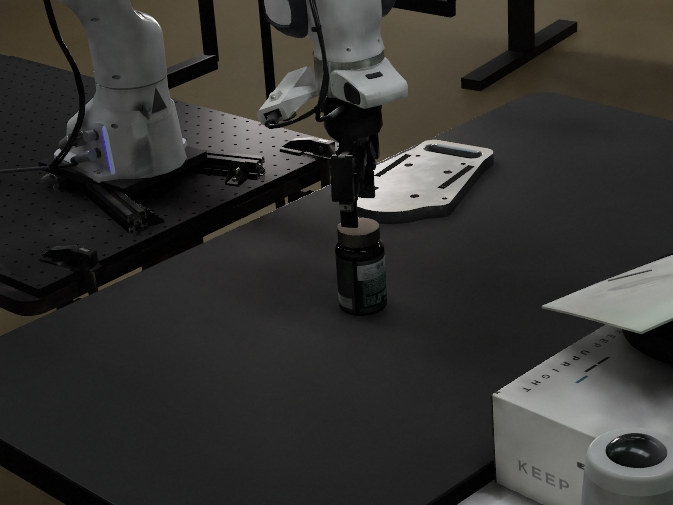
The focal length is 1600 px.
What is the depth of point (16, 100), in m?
2.94
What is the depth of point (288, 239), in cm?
232.4
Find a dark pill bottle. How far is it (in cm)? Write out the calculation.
Location: (368, 273)
Opposite edges: (337, 279), (385, 277)
Apparent size = sqrt((385 - 337)^2 + (279 - 277)^2) = 48 px
Physical size: about 6.4 cm
Depth = focal length * physical size / apparent size = 1600 * 6.4 / 48 = 213.3 cm
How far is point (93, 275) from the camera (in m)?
2.26
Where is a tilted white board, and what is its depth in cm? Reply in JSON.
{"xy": [652, 296], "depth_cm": 170.4}
